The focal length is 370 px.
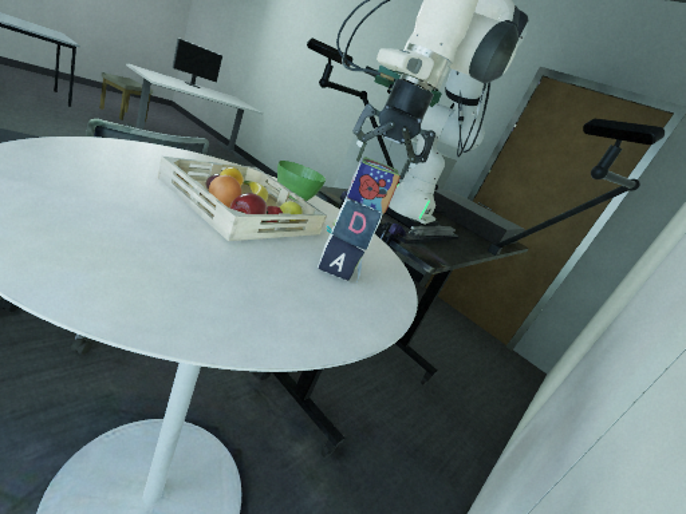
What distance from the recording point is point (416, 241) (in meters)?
1.274

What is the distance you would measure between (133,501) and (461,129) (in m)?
1.624

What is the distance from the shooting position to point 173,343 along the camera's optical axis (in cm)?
44.5

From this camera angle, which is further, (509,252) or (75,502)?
(509,252)

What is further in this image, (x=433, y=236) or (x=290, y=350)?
(x=433, y=236)

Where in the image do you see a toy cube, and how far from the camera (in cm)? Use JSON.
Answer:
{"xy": [334, 259], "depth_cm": 75.5}

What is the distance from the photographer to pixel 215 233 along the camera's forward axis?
28.87 inches

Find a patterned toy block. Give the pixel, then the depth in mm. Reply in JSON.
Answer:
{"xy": [354, 221], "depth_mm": 720}

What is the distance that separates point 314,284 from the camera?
70.6cm

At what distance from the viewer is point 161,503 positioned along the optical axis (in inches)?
48.05

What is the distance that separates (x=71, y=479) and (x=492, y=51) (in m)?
1.665

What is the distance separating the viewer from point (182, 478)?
1.314m

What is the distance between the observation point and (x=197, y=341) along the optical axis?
0.462 meters

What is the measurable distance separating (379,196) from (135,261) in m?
0.431

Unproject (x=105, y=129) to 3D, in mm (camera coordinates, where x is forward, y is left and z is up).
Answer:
(1239, 807, 434)

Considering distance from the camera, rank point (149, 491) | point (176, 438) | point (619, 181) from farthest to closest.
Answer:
point (149, 491)
point (176, 438)
point (619, 181)

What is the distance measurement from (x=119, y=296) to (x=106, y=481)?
112.9 cm

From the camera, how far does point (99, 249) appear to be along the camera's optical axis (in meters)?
0.549

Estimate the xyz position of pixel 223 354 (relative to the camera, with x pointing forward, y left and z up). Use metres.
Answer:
(0.461, 0.151, -0.123)

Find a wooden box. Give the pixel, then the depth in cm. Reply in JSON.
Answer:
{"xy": [235, 230], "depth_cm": 72.4}
